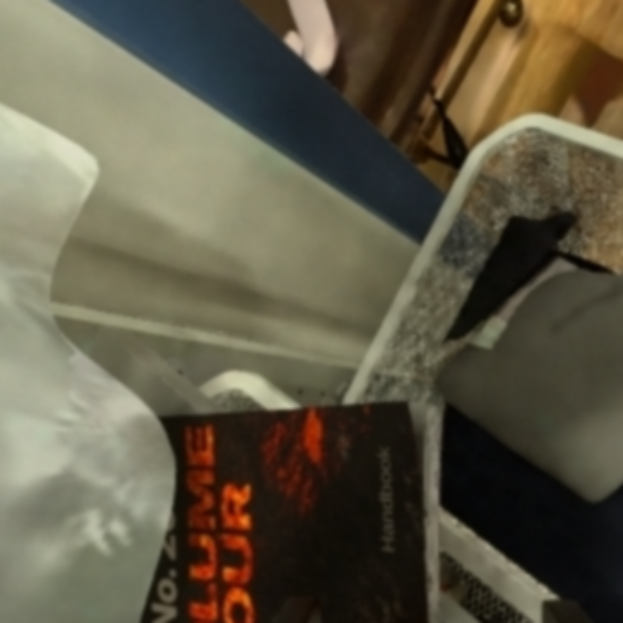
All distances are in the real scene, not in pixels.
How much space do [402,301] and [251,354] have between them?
0.138m

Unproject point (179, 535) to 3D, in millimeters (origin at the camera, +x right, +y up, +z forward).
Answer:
(-57, -101, 240)

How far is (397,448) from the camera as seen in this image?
0.574 ft

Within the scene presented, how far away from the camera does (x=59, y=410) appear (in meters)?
0.197

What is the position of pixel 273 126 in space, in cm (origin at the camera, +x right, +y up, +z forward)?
(-1.8, 10.5, 35.7)

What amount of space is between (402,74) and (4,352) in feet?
2.079

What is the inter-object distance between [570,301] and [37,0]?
1.217 feet

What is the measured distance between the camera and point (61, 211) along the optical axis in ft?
0.725

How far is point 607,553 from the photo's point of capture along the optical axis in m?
0.393

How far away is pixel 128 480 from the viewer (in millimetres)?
199

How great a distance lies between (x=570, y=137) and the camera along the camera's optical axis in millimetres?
424

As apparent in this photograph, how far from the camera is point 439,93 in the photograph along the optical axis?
1.231 m

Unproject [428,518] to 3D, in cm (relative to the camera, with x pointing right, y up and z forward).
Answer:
(3.9, -7.0, 17.0)

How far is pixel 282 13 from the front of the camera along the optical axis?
87.3 centimetres

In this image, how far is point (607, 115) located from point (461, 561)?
1025 mm

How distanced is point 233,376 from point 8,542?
0.171m

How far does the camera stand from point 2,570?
0.554 ft

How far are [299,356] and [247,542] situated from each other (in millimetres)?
232
